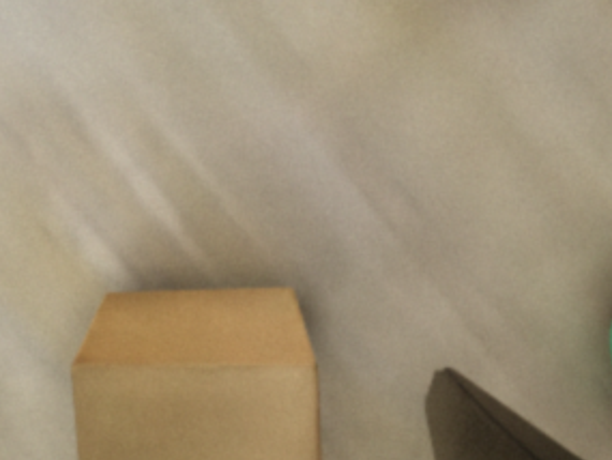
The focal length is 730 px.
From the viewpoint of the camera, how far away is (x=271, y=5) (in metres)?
0.135

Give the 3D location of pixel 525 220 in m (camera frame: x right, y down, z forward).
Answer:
(0.043, -0.002, 0.149)

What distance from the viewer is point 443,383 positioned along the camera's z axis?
11.7 cm

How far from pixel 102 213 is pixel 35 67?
0.031 metres

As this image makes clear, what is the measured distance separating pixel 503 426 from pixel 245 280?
6.5 centimetres

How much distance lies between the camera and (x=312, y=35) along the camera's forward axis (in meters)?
0.137

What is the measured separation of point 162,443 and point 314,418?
0.023m

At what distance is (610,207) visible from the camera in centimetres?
15.0

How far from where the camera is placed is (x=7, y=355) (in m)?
0.146

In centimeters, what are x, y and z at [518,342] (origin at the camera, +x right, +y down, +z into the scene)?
(4.3, 2.2, 15.5)

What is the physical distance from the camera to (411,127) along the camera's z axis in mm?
143

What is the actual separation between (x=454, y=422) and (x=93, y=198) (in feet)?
0.253

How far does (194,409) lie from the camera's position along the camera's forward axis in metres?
0.111

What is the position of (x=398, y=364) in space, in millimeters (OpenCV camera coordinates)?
(18, 27, 154)

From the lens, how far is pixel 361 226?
0.147m

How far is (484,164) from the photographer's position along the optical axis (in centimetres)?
14.6
